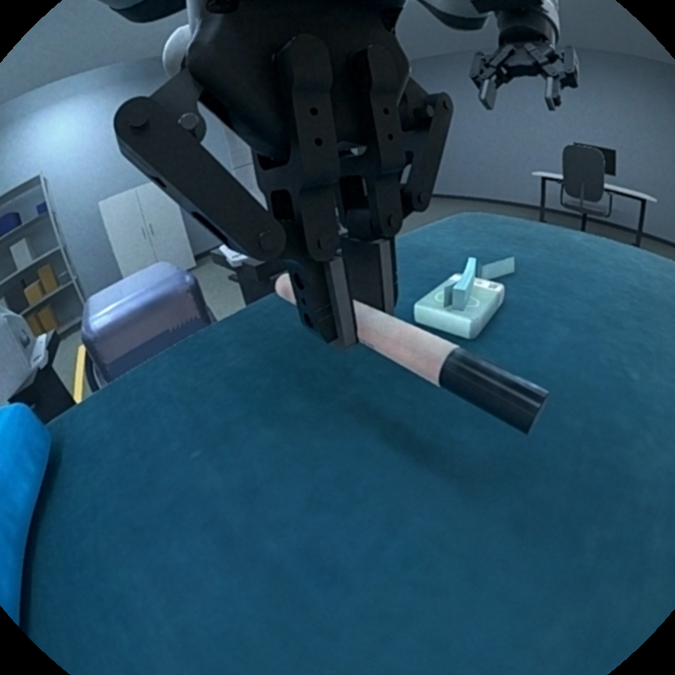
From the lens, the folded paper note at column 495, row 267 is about 29.7 centimetres away.
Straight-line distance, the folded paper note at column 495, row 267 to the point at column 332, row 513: 29.7 centimetres.
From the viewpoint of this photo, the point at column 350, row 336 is 11.0 centimetres away.
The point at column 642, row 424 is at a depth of 11.3 centimetres.
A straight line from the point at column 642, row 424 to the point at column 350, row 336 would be 19.6 centimetres long.
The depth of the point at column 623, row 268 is 29.3 centimetres.
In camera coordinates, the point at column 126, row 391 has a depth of 22.1 centimetres.
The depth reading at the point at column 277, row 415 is 18.1 centimetres.
